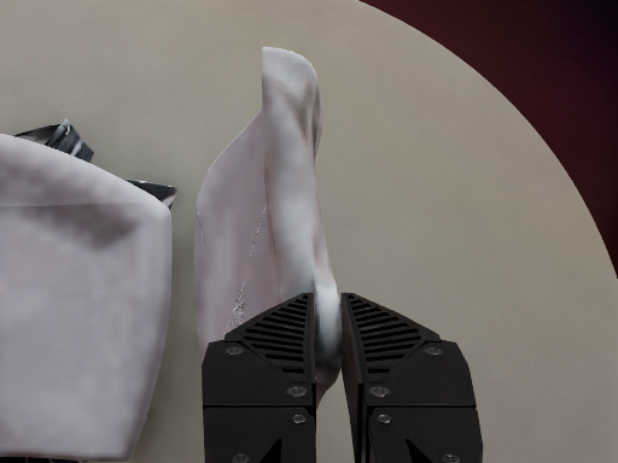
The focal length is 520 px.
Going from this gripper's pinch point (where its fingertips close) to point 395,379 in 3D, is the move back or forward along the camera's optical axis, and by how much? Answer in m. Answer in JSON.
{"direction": "back", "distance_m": 0.062}

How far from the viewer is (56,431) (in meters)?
0.326

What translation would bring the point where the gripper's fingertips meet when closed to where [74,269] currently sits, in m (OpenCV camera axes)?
(-0.158, -0.011, 0.149)

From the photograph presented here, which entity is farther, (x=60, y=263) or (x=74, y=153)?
(x=74, y=153)

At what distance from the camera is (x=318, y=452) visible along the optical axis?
441 millimetres

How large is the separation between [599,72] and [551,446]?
1.266 m

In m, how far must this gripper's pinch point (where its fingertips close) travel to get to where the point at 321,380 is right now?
0.018

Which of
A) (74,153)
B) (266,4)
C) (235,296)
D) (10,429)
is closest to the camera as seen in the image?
(235,296)

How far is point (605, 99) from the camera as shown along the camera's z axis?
142.7 centimetres

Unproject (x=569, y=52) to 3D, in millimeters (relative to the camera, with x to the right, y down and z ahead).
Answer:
(704, -485, 1413)

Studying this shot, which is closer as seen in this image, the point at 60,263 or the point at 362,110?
the point at 60,263

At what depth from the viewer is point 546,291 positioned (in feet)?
1.679

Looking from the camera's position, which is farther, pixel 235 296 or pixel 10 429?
pixel 10 429

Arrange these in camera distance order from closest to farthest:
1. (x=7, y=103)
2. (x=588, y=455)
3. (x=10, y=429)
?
1. (x=10, y=429)
2. (x=7, y=103)
3. (x=588, y=455)

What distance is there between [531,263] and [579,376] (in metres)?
0.121

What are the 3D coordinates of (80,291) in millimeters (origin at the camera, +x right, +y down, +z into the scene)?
(-147, 38, 337)

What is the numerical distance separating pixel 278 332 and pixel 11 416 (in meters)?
0.258

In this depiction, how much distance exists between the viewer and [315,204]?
20.0 cm

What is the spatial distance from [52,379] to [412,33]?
42.4cm

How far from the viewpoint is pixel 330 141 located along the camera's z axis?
47.3 cm

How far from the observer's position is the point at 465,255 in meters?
0.494

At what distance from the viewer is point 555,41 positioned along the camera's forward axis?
140.6 cm

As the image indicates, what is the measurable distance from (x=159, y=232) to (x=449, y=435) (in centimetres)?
26.4

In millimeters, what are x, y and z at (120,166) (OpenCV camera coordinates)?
(-154, -53, 426)

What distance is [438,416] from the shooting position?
109 mm

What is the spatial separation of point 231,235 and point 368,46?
0.928 feet

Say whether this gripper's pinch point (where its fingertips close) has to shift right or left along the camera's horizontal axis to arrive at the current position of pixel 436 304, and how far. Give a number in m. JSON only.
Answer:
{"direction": "right", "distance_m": 0.111}
